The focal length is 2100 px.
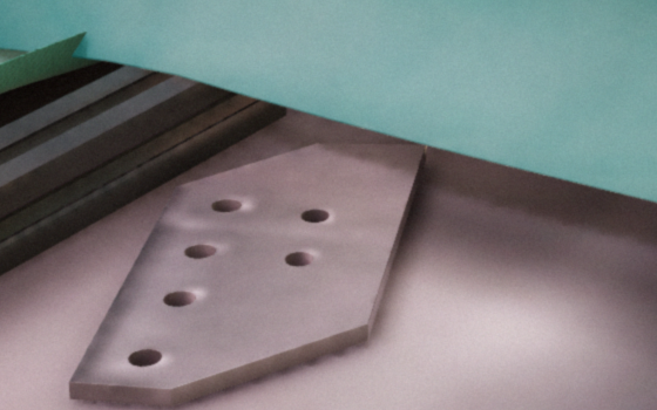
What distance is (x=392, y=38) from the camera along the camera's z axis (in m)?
0.432

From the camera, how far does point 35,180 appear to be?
425 millimetres

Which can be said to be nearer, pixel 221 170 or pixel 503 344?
pixel 503 344

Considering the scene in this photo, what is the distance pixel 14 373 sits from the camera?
15.46 inches

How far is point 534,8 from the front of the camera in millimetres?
416

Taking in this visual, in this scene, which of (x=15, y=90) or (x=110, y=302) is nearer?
(x=110, y=302)

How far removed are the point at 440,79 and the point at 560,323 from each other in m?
0.058

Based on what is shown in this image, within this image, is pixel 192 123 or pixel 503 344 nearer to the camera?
pixel 503 344

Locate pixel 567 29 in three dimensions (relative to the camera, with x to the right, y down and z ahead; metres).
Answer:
(0.047, -0.035, 0.413)

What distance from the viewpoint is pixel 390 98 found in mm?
431

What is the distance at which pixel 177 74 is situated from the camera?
458 mm

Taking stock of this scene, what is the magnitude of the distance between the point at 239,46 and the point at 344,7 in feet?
0.085

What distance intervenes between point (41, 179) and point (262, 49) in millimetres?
57

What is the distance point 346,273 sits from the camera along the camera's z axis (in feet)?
1.354

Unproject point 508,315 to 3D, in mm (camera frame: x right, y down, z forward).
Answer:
(35, 21, 406)

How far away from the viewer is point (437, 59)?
0.427 metres

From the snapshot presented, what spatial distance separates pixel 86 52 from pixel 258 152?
4.5 cm
